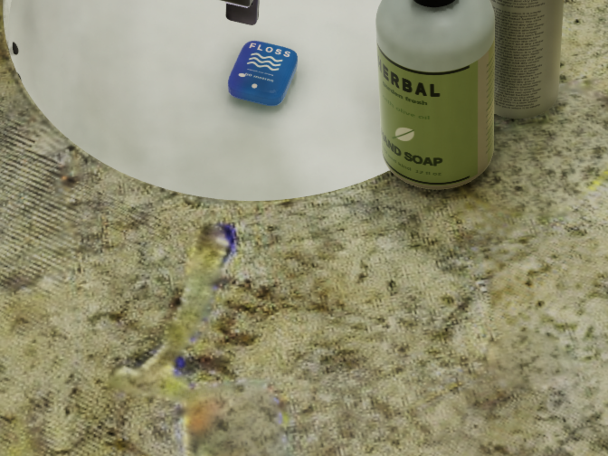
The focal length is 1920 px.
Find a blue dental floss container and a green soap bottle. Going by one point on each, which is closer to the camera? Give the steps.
Blue dental floss container: at (275, 66), depth ≈ 145.1 cm
Green soap bottle: at (423, 56), depth ≈ 108.7 cm
Comparison: 108.7 < 145.1
Closer to the camera: green soap bottle
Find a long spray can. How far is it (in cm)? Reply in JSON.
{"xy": [523, 79], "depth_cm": 117.4}
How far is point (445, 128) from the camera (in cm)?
112.4
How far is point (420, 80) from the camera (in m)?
1.100
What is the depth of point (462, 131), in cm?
112.8
